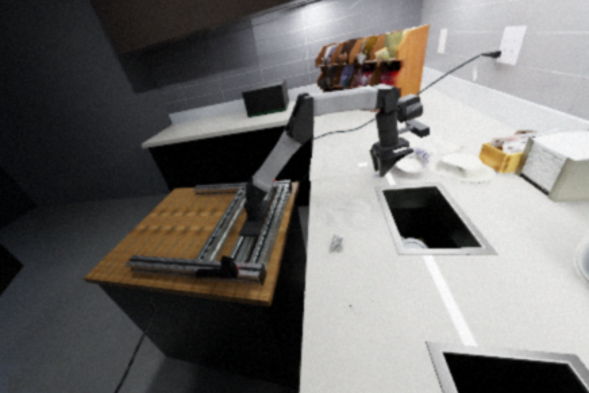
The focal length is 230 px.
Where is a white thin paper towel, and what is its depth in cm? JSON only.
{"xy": [341, 210], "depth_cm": 70.5}
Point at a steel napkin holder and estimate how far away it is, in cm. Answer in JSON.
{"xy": [580, 166], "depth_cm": 50.7}
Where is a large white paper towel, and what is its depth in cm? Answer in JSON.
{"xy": [328, 168], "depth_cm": 93.7}
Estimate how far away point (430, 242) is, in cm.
86.8
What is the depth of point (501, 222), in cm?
54.8
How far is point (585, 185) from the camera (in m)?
0.526
